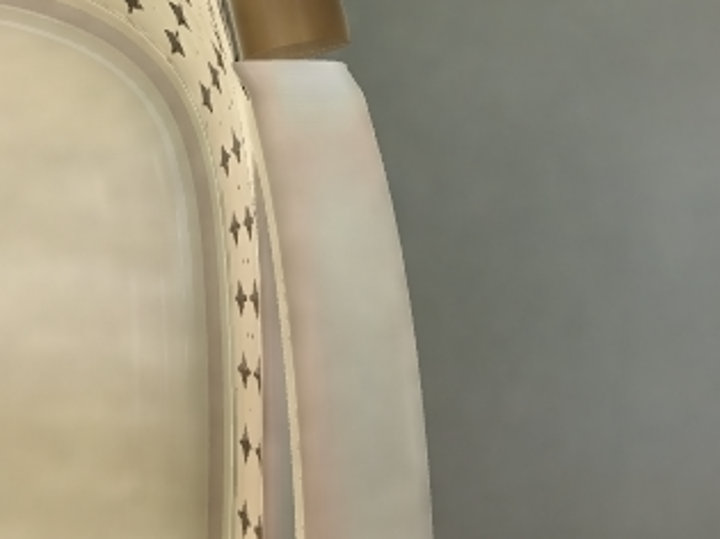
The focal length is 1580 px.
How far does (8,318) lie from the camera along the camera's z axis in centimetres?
28.1

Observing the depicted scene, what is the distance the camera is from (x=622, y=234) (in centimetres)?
28.9

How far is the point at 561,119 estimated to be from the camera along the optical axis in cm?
28.8

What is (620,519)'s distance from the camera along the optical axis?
0.290 meters

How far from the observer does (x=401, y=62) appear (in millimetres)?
288

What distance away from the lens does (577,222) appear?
0.947 feet

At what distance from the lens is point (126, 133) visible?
0.284 m

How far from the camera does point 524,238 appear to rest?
0.289 m

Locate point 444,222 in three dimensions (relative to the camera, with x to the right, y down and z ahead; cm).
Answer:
(1.6, -0.9, 28.9)

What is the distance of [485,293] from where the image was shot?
28.9 cm
